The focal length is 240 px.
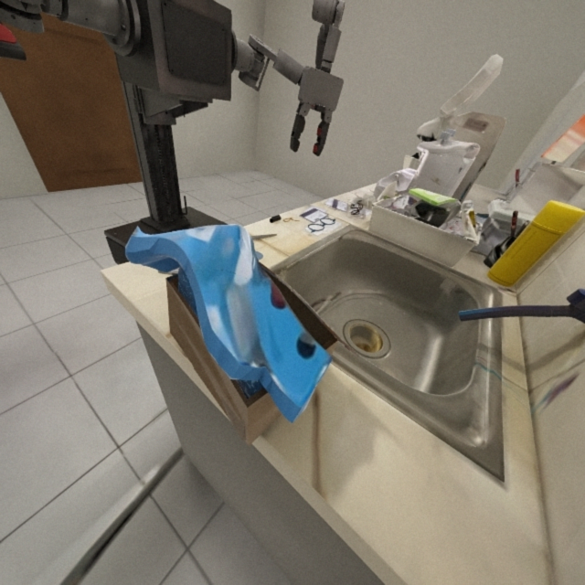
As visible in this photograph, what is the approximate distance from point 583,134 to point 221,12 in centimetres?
107.0

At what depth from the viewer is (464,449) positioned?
0.850 ft

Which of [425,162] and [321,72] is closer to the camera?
[425,162]

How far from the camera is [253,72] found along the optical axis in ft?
3.448

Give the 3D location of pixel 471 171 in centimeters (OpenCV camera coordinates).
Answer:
(65.7, -44.5, 86.6)

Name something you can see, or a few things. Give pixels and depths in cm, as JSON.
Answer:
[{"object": "yellow cylinder", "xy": [513, 259], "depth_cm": 54.2}, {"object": "white basket", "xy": [441, 246], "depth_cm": 59.0}, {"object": "orange box", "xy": [563, 151], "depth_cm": 56.1}, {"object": "steel sink", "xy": [417, 295], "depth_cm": 63.3}]

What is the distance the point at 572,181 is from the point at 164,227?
1.498 metres

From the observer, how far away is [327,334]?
24.5 cm

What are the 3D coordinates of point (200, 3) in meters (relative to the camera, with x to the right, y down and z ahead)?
(-0.273, -0.860, 0.701)

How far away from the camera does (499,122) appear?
30.54 inches

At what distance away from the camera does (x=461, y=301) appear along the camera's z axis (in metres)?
0.550

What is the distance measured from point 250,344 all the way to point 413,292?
0.589 meters

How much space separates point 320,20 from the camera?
0.879 metres

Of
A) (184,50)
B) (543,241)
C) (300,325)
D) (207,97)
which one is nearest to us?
(300,325)

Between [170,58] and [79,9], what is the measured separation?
8.06 inches

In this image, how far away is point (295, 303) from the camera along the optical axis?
274mm

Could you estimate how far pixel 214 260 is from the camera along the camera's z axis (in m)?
0.205

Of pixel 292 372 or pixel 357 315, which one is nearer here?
pixel 292 372
